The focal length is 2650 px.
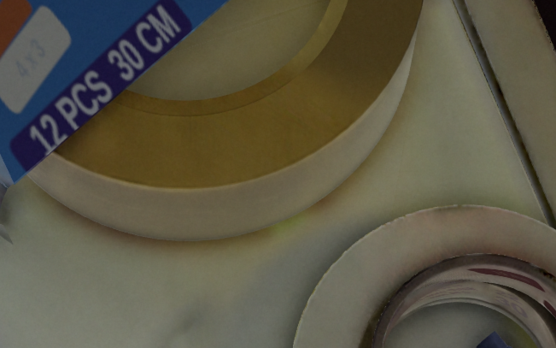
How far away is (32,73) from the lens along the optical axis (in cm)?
48.0

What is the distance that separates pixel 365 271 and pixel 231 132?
0.133 ft

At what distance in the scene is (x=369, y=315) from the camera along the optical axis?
49.6cm

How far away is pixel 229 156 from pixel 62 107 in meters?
0.031

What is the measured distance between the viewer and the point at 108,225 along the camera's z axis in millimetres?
520

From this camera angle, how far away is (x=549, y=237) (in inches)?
19.67

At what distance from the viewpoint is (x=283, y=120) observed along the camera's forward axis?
0.480m

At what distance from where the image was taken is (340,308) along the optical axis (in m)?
0.497

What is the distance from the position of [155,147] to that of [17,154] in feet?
0.081

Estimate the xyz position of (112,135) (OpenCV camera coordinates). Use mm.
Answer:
(-30, -7, 479)

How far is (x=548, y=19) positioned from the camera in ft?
2.645

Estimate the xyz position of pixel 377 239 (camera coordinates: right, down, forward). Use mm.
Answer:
(19, 12, 500)

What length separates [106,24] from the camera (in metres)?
0.483

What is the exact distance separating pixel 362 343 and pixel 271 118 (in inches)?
1.87
